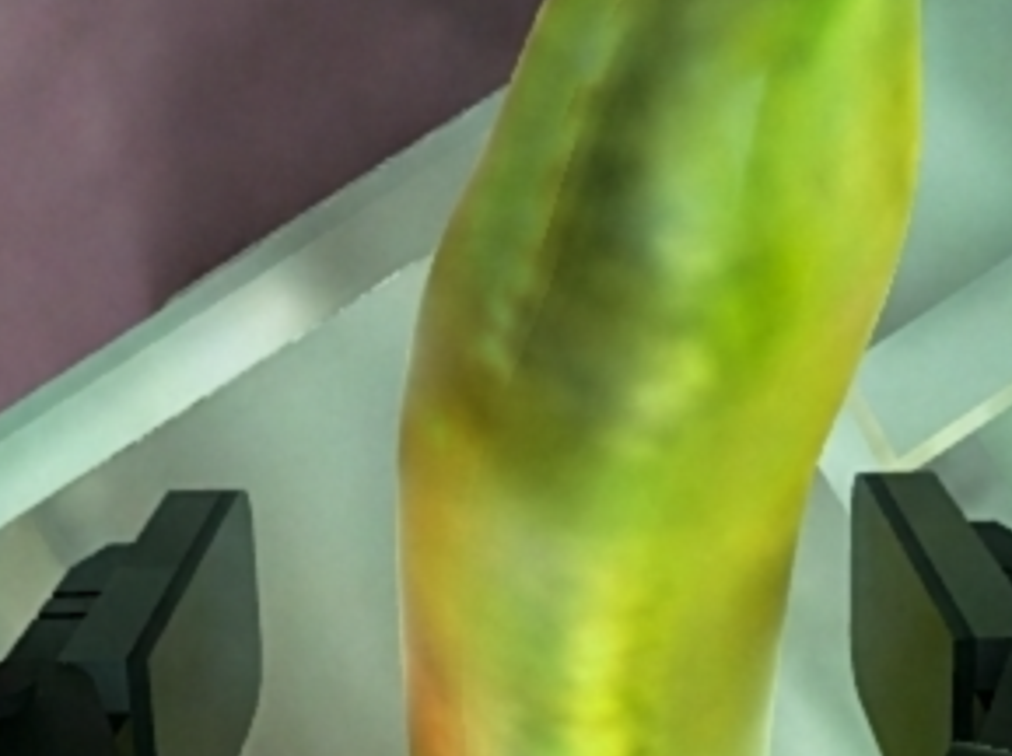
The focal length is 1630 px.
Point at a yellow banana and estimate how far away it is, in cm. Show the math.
Position in the image: (639, 386)
Opposite edges: (424, 283), (857, 371)
Apparent span = sqrt((857 - 424)^2 + (371 - 283)^2) = 442 px
Real span: about 3.4 cm
Depth = focal length * real span / apparent span = 1630 * 3.4 / 442 = 12.5 cm
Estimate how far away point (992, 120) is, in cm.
20.0
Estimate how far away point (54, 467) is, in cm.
13.7
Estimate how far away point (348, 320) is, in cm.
19.3
